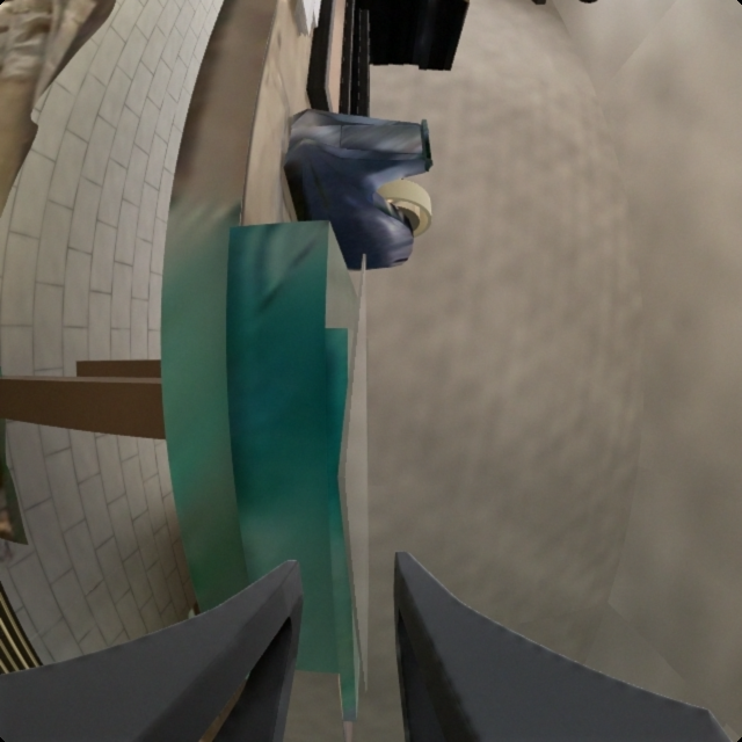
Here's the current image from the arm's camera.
what's the in-plane offset to point (x=305, y=268) from the tool tip's line
I need it in m. Positive means right and down.
(-0.022, -0.084)
Looking through the wrist camera, do I go up or down to face the glass pane at pixel (x=354, y=365) head-on?
up
Is the gripper pointing at point (x=325, y=451) tightly enough, meaning within 0.03 m? (yes/no)
yes
Is the gripper lined up with point (x=303, y=566) to within 0.027 m? (yes/no)
no
How far is the blue tape dispenser at pixel (x=333, y=155) laterally from where the fingertips are (m)? Positive means right.
-0.022
If the hand keeps moving straight where it points, how far until the fingertips are level with the blue tape dispenser at pixel (x=333, y=155) (m)?
0.179
